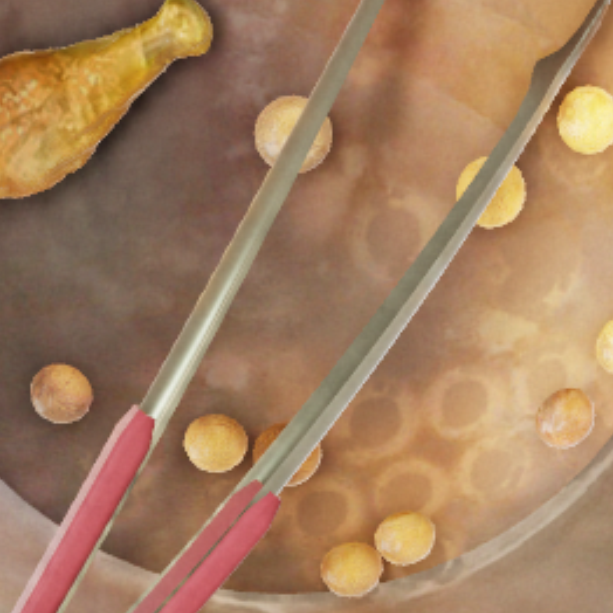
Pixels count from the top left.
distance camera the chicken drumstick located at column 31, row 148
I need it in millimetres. About 228 millimetres.
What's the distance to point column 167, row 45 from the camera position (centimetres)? About 23.2 centimetres.
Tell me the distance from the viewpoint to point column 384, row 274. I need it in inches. About 10.8 inches.
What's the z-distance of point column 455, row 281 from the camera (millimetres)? About 278 millimetres.
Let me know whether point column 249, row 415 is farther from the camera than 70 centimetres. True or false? False.
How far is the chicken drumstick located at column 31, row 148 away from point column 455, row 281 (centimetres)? About 16.1 centimetres.
